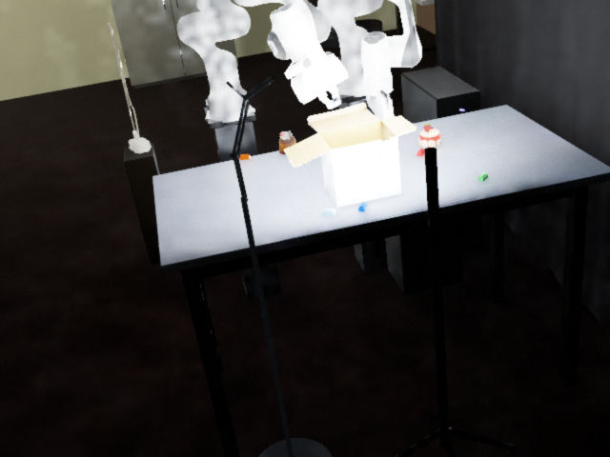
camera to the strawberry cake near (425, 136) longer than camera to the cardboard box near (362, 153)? Yep
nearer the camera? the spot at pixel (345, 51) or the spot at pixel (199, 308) The spot at pixel (199, 308)
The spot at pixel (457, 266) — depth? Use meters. 2.86 meters
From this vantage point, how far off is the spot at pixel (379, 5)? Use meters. 2.63 meters
